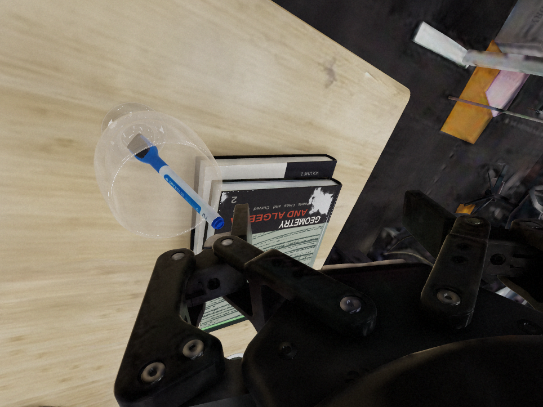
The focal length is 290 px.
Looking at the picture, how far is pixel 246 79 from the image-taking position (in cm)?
33.3

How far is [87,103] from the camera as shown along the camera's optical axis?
0.266m

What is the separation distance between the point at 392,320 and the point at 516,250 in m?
0.072

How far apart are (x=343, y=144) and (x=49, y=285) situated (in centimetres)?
44.3

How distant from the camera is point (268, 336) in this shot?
0.075 meters

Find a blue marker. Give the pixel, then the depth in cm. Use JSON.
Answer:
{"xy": [203, 211], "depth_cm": 21.8}

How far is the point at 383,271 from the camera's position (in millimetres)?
96

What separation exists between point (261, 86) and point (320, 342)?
32.6 centimetres

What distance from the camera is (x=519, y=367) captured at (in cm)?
3.6

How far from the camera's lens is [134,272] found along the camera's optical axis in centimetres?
38.3

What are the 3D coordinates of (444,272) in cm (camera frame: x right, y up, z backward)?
(5.0, -2.0, -8.3)

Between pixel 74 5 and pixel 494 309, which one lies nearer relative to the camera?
pixel 494 309

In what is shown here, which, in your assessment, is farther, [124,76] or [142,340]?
[124,76]

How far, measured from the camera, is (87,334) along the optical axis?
393 mm

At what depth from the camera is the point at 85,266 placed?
1.127ft

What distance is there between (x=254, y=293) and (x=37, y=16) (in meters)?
0.275

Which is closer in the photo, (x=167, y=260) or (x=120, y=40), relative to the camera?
(x=167, y=260)

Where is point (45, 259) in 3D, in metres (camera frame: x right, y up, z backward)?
(-0.247, -0.062, -0.315)
